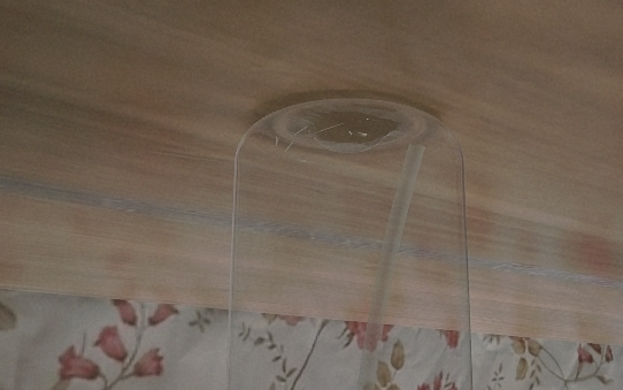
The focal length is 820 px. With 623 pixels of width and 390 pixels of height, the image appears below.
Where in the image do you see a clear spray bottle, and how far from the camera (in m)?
(386, 323), 0.177 m

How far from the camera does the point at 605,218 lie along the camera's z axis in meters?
0.320

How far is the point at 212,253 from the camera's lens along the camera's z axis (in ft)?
1.322

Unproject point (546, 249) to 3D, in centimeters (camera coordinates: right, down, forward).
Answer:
(11.0, 2.5, 38.3)

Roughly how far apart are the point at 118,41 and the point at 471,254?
26.5 cm

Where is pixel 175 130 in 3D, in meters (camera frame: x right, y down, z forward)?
(-0.037, -0.018, 0.224)

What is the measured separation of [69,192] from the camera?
29.1 cm

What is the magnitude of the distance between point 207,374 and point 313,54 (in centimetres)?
47.4

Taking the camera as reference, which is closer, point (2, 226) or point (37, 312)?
point (2, 226)

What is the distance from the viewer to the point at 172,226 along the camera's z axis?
0.342 meters

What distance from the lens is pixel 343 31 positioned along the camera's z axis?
0.164 metres

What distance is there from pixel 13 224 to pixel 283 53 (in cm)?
21.0

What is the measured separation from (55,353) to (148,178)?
1.040 feet

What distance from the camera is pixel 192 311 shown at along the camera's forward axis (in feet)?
2.018

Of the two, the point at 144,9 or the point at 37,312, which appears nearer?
the point at 144,9

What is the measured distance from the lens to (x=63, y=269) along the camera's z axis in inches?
17.88

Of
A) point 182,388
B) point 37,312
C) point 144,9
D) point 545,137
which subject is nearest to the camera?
point 144,9

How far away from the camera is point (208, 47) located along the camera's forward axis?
0.172m
